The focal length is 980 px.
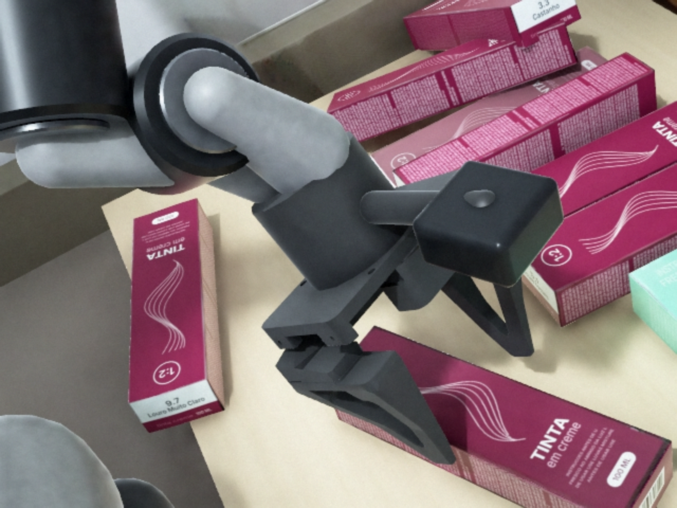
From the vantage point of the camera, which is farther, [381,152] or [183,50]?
[381,152]

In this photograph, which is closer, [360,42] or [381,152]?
[381,152]

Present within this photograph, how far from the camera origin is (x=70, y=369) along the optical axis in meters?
0.70

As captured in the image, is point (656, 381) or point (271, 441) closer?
point (656, 381)

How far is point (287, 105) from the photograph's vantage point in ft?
1.28

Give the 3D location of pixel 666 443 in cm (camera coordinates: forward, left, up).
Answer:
(44.3, -14.8, -8.6)

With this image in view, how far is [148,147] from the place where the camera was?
37.6 cm

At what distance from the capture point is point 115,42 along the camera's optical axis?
0.37m

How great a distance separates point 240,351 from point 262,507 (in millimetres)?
116

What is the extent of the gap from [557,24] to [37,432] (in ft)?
1.40

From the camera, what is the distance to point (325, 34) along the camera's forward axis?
2.563ft

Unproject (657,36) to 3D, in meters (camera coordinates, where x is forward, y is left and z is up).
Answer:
(0.718, -0.233, 0.159)

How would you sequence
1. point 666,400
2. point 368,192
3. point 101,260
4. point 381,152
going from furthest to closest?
point 101,260
point 381,152
point 666,400
point 368,192

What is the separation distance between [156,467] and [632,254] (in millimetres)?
311

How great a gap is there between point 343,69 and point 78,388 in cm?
33.1

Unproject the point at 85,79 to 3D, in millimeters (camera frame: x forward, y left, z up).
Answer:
(352, 91, 62)

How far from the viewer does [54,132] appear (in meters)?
0.36

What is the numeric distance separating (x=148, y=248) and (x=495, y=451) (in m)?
0.29

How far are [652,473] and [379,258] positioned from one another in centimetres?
15.5

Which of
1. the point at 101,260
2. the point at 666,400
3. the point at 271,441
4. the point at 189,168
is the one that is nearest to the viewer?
the point at 189,168

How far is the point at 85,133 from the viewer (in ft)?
1.21

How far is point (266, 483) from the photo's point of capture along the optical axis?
528mm

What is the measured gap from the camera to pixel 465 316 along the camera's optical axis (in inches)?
22.57
